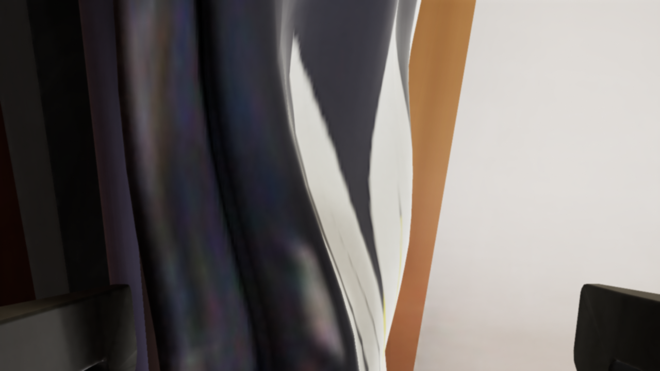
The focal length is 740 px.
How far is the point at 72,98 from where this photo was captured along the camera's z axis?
0.604 ft

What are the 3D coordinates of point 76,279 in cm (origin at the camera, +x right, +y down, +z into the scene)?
(-6.8, 2.5, 19.8)

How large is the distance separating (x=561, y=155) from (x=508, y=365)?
1.538 ft

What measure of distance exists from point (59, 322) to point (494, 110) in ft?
3.700

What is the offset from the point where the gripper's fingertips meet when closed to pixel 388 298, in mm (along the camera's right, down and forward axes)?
(6, -2, 14)

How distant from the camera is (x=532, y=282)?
134.2cm

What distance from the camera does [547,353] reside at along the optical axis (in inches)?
56.19

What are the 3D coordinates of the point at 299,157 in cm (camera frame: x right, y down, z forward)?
(-0.4, -0.4, 10.1)

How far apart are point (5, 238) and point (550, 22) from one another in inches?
32.45

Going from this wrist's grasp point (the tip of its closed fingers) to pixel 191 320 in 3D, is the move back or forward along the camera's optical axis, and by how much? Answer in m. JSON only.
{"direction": "back", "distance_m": 0.035}

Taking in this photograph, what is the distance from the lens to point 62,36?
0.174m

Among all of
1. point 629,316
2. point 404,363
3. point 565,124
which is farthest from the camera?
point 404,363

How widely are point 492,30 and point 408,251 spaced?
40.8 centimetres

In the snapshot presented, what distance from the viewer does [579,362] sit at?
0.400 feet

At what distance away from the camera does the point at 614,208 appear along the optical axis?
4.106 feet

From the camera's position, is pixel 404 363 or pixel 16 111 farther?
pixel 404 363

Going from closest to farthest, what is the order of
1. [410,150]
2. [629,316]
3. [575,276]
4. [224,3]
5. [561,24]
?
[224,3]
[629,316]
[410,150]
[561,24]
[575,276]

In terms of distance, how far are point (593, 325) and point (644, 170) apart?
119.3cm

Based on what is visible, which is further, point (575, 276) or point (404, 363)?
point (404, 363)

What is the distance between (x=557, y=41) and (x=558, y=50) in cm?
1.4

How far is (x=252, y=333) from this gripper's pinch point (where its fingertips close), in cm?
3.2

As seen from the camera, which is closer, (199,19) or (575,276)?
(199,19)

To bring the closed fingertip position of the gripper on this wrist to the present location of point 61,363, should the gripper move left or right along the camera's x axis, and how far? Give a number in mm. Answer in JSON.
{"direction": "left", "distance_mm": 37}

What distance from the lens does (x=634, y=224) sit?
1.265 metres

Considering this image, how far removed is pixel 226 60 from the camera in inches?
3.14

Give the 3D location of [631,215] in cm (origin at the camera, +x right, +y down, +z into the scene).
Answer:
(50.9, 5.0, 125.6)

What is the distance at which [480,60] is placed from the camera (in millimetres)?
1130
